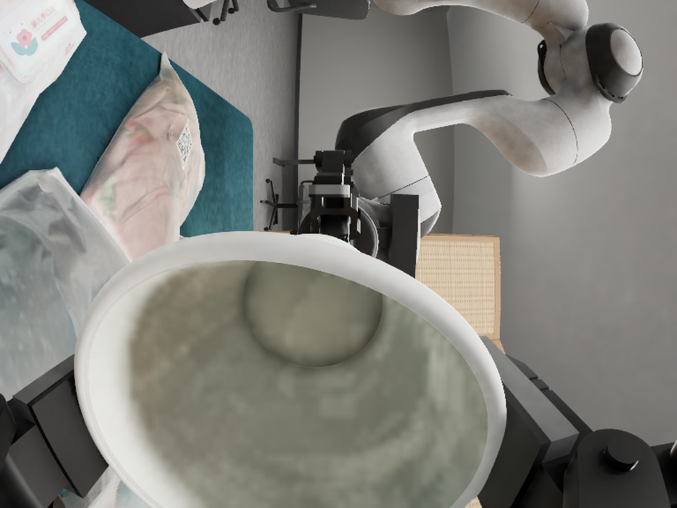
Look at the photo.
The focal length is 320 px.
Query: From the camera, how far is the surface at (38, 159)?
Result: ~16.4 cm.
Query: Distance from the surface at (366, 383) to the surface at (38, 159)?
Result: ~28.3 cm.
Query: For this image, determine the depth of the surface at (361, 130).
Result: ~35.5 cm.
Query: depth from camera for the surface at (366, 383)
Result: ~9.9 cm.
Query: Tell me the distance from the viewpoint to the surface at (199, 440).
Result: ~6.6 cm.
